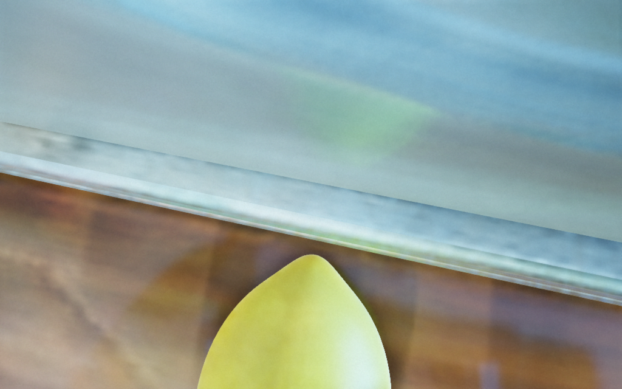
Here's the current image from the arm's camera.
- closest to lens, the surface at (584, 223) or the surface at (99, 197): the surface at (584, 223)
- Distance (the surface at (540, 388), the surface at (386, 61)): 4.2 in
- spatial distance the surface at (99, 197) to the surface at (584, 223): 4.8 in
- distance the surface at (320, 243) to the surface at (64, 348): 3.0 in
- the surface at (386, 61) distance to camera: 1.3 in
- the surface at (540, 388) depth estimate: 4.3 in
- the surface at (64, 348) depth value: 4.9 in
